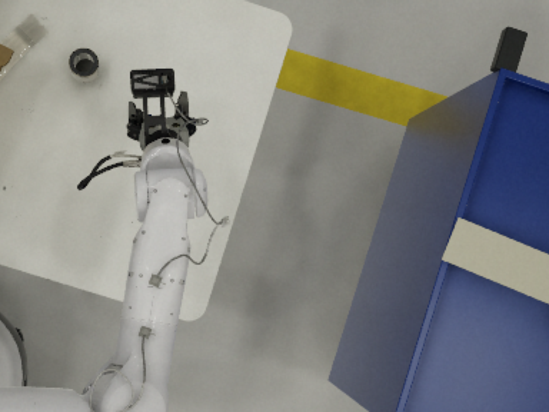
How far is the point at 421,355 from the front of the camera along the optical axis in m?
1.962

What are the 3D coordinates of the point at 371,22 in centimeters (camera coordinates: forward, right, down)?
(281.2, 24.2, -46.1)

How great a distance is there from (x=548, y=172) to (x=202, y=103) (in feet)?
2.086

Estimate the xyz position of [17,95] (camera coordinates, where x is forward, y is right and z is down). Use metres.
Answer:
(2.014, -0.461, -0.199)

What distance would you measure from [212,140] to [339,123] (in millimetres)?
797

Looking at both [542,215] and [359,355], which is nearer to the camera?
[542,215]

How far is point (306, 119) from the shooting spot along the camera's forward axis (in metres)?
2.786

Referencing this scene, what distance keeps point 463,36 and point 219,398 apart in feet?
3.583

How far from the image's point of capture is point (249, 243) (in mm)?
2758

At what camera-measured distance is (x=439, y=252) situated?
1985 mm

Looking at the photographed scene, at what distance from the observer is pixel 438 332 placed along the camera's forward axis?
6.451 feet

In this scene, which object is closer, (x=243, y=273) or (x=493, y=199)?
(x=493, y=199)

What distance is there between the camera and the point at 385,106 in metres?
2.806

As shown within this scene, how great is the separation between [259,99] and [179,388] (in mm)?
942

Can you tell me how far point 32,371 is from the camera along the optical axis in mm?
2693

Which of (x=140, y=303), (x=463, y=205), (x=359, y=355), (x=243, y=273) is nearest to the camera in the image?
(x=140, y=303)

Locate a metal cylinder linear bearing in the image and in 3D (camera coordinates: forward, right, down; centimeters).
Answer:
(80,76), at (195.8, -33.9, -22.6)

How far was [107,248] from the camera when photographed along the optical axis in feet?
6.626
